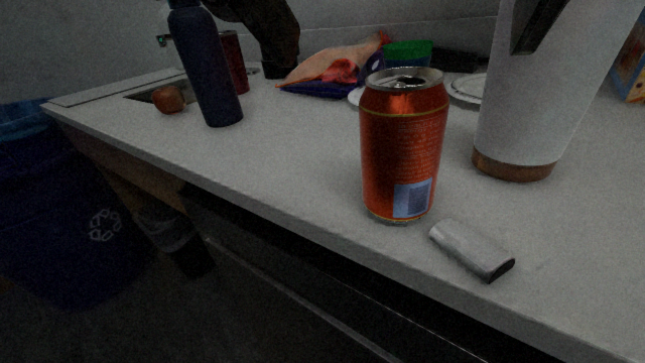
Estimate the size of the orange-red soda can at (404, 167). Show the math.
True span ≈ 12.8 cm
Opposite edges: (404, 66), (404, 223)
Span in the image = 223 − 66 = 157 px
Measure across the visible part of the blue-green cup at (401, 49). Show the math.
True span ≈ 7.4 cm
Opposite edges: (384, 51), (432, 47)
Span in the image = √((432 − 384)² + (51 − 47)²) = 48 px
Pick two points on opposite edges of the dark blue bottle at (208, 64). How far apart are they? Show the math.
True span ≈ 7.1 cm
Opposite edges: (186, 72), (226, 59)
Span in the image = √((226 − 186)² + (72 − 59)²) = 42 px
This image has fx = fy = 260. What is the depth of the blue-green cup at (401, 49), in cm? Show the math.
Distance from the camera = focal length × true span / span in the image = 260 × 7.4 / 48 = 40.1 cm
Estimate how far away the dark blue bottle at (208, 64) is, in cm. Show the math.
Distance from the camera = focal length × true span / span in the image = 260 × 7.1 / 42 = 44.0 cm
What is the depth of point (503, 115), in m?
0.23
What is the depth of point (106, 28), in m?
1.41
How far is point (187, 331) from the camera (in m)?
1.06
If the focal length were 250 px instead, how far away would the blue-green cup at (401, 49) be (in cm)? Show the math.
Distance from the camera = focal length × true span / span in the image = 250 × 7.4 / 48 = 38.5 cm
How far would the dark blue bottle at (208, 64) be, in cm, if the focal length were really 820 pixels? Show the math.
Distance from the camera = focal length × true span / span in the image = 820 × 7.1 / 42 = 138.6 cm
